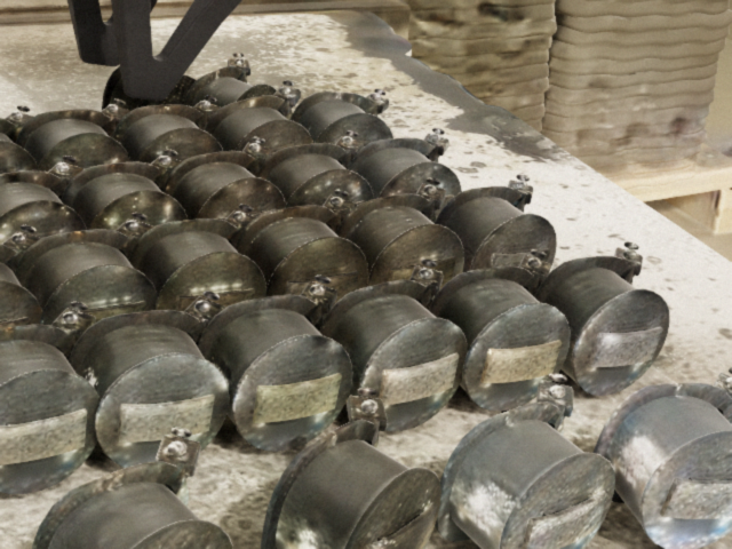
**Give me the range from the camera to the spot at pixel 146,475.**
25.3cm

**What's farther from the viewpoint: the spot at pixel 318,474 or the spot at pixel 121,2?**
the spot at pixel 121,2

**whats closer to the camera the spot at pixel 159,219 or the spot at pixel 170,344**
the spot at pixel 170,344

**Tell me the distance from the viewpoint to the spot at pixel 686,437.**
28.2cm

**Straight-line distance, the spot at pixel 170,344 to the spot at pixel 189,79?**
18.8cm

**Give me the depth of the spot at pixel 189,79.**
46.8cm

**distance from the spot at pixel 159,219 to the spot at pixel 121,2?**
8.6cm

